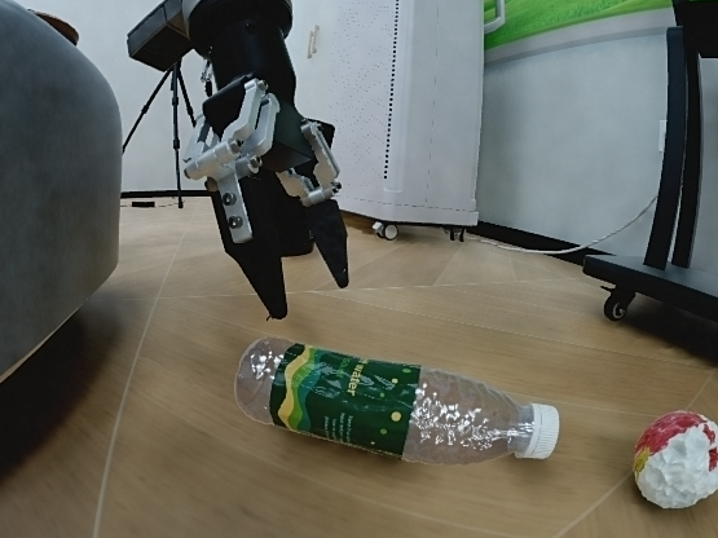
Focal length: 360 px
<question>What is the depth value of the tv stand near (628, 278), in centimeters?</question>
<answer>38.7 cm</answer>
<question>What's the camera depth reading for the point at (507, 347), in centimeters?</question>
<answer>34.2 cm</answer>
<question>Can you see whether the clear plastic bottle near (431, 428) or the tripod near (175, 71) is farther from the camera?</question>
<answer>the tripod</answer>
